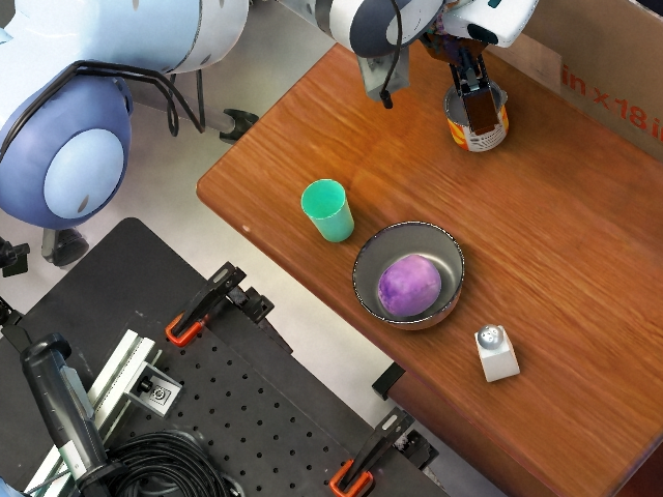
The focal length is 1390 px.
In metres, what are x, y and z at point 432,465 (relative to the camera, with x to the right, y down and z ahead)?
(0.160, 0.344, 2.200)

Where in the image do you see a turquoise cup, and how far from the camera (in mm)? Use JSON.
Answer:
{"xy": [321, 200], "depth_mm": 1530}

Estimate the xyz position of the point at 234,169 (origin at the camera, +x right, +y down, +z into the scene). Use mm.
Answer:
(-113, -92, 1617)

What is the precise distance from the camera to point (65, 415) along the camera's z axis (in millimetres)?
1433

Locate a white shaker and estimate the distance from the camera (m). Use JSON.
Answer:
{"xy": [507, 364], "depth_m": 1.397}

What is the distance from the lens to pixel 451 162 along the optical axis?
1.55 meters

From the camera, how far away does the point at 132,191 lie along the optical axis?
8.464 feet

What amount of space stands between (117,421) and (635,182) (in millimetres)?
611

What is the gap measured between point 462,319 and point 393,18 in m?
0.39

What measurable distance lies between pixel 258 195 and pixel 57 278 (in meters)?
1.03

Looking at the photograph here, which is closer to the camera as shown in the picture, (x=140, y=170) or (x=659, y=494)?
(x=659, y=494)

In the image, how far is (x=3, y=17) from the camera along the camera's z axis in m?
2.15

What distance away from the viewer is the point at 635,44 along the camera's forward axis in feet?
4.72

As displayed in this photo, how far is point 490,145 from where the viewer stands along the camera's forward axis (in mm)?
1539

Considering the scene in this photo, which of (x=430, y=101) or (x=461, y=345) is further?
(x=430, y=101)

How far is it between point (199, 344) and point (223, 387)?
0.201ft

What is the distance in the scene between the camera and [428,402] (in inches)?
85.88

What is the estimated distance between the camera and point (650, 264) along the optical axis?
4.720 feet

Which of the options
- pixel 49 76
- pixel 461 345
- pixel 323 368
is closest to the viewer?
pixel 49 76

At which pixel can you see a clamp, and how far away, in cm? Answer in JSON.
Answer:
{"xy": [207, 300], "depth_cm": 152.1}
